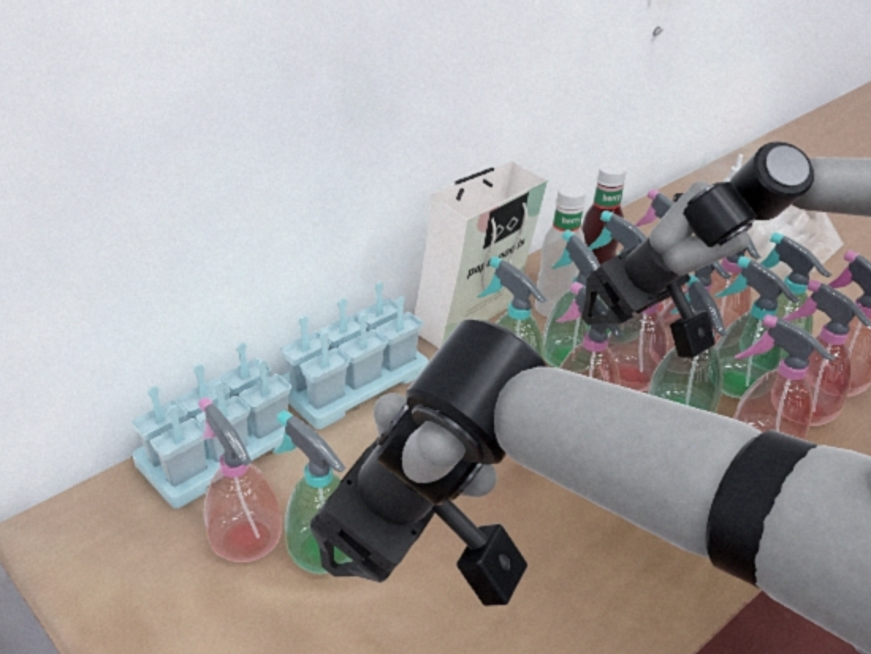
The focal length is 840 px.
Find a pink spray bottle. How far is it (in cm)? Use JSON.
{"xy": [232, 528], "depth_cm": 92.9}
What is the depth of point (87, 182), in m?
0.893
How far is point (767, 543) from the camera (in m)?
0.324
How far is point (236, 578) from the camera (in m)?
0.960
